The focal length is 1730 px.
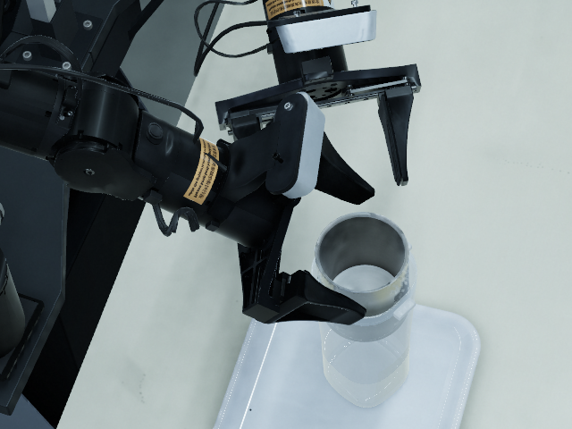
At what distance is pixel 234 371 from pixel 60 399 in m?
0.644

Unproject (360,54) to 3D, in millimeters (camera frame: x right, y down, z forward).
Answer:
(71, -151, 1636)

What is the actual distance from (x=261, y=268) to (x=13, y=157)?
0.410 metres

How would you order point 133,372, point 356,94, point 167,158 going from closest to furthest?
point 167,158
point 356,94
point 133,372

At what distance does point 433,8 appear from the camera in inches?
65.39

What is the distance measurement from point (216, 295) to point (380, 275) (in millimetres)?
200

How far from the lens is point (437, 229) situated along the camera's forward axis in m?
1.530

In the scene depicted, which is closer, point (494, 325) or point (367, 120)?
point (494, 325)

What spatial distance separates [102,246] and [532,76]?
21.61 inches

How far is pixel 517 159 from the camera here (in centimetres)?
156.5

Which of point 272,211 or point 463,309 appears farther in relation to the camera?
point 463,309

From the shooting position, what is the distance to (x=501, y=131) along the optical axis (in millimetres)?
1581

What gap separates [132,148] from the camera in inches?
46.59

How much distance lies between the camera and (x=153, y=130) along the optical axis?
1178 mm

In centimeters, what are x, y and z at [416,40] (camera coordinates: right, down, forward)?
(12.3, -16.5, 164.1)

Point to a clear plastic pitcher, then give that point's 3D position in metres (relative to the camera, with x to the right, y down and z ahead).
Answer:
(356, 371), at (0.056, 0.125, 1.378)

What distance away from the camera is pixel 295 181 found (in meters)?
1.160

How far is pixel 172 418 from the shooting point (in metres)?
1.444
